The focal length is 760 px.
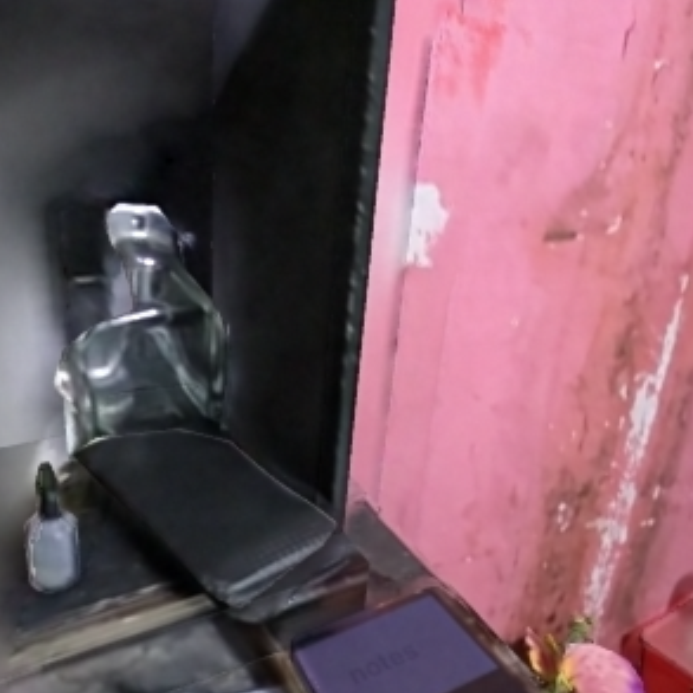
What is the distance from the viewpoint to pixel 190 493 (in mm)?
316

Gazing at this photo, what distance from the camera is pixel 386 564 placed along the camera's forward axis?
14.55 inches

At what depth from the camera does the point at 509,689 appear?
11.64 inches

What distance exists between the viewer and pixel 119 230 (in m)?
0.332

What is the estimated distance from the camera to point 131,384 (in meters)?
0.363

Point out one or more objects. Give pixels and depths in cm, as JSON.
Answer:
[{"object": "black case", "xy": [228, 549], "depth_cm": 29.0}]

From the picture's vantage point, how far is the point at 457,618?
32.7 centimetres

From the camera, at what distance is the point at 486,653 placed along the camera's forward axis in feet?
1.020

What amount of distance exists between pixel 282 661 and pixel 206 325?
154 millimetres

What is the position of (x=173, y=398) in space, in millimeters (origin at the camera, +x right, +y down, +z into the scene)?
(-85, 26, 373)

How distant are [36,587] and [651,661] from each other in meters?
0.671

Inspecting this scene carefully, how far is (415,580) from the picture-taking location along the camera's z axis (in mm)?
361

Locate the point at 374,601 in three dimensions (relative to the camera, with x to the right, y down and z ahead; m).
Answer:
(0.012, 0.116, 0.346)
